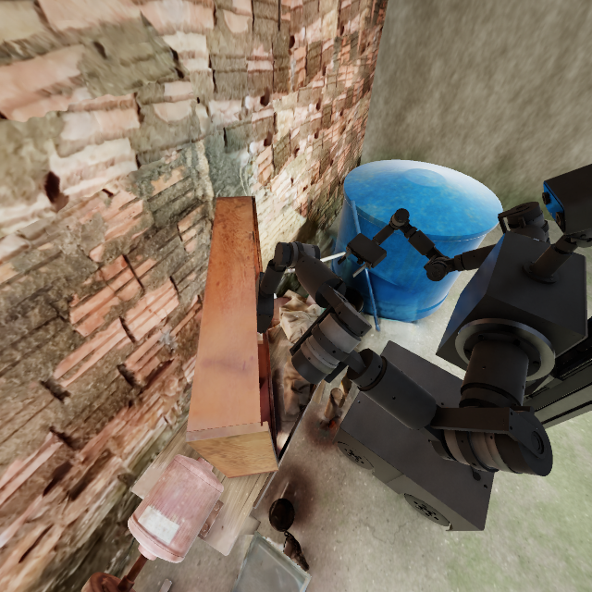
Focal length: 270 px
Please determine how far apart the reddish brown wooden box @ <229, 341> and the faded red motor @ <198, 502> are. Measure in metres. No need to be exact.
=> Approximately 0.33 m
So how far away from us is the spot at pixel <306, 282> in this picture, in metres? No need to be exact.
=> Approximately 0.53 m
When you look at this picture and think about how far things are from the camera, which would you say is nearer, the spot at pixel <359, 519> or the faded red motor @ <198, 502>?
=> The faded red motor @ <198, 502>
